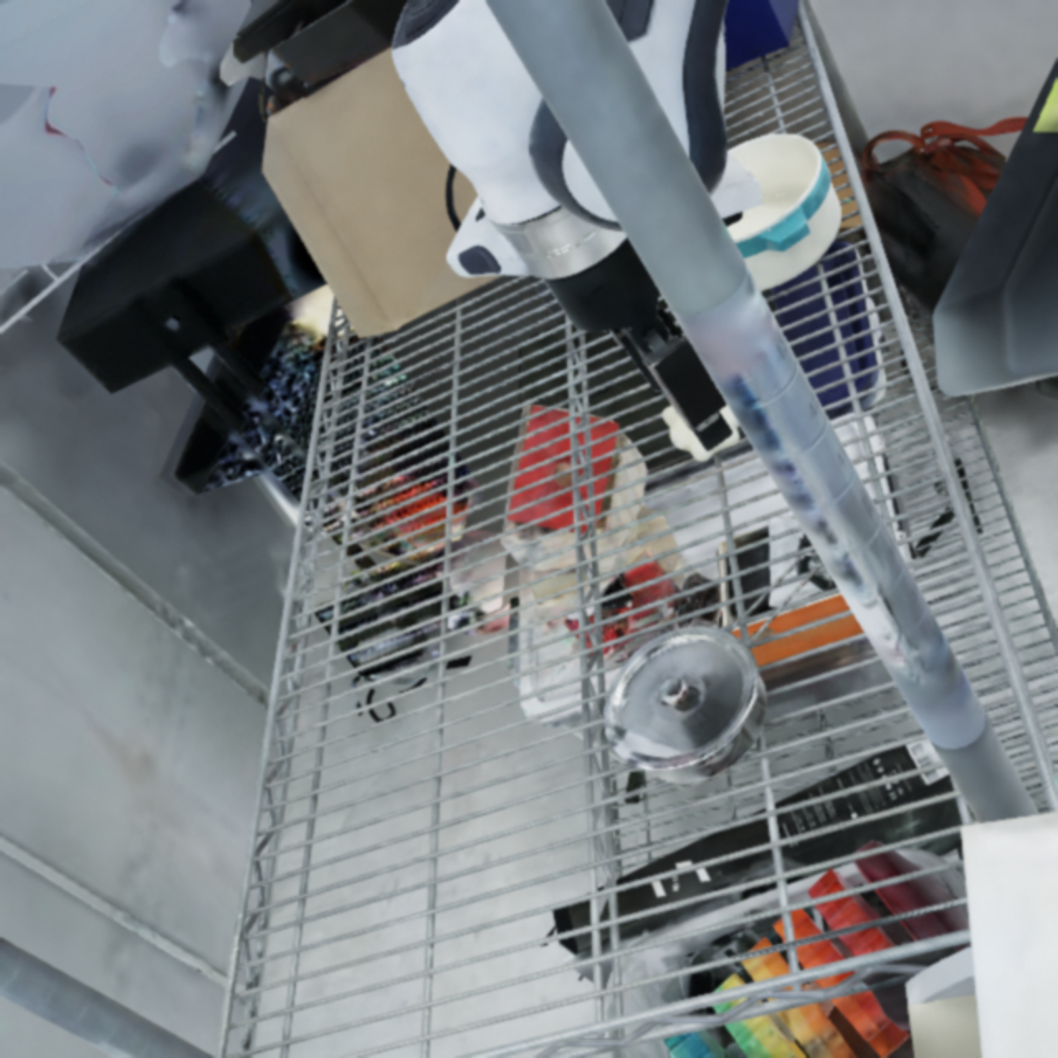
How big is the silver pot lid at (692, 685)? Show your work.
Physical span ≈ 10.0 cm
Edges: (621, 757), (739, 639)
Apparent span = √((739 - 621)² + (757 - 639)²) = 167 px
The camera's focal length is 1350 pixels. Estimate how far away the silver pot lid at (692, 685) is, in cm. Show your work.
Depth = focal length · physical span / apparent span = 1350 · 10.0 / 167 = 80.8 cm
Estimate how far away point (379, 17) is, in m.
1.20
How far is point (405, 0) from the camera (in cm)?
120.3
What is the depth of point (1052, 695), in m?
1.53
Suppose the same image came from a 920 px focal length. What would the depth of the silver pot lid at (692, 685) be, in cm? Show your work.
Depth = focal length · physical span / apparent span = 920 · 10.0 / 167 = 55.1 cm
